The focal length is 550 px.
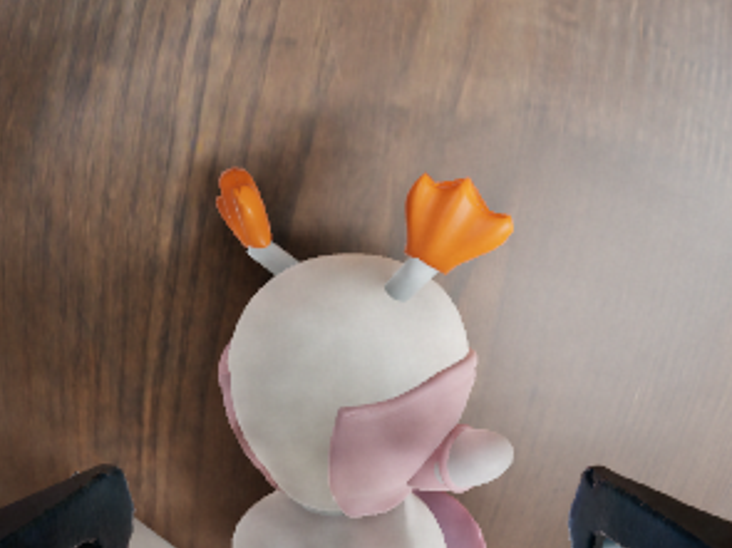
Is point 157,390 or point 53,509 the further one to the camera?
point 157,390

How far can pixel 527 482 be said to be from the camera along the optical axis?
0.156 metres

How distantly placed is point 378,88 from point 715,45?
3.94 inches

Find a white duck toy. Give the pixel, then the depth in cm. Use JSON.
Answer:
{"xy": [378, 338], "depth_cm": 9.4}

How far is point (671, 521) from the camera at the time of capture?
0.062 m

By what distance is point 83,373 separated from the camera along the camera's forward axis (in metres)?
0.142

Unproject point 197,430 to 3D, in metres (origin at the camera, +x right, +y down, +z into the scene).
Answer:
(-0.048, 0.045, 0.147)

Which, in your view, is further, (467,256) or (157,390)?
(157,390)

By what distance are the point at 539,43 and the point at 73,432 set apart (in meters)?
0.173

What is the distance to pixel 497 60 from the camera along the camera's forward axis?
0.413 feet

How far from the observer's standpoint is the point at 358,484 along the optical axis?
0.099 m

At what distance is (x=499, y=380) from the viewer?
0.147 m

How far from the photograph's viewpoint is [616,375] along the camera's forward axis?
0.486 feet

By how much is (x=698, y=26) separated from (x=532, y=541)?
168 millimetres

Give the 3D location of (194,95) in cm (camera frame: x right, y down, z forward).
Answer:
(-4.2, -4.4, 12.5)

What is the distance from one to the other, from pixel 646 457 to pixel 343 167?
132mm

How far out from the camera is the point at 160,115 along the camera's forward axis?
0.126 meters

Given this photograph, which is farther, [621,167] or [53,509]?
[621,167]
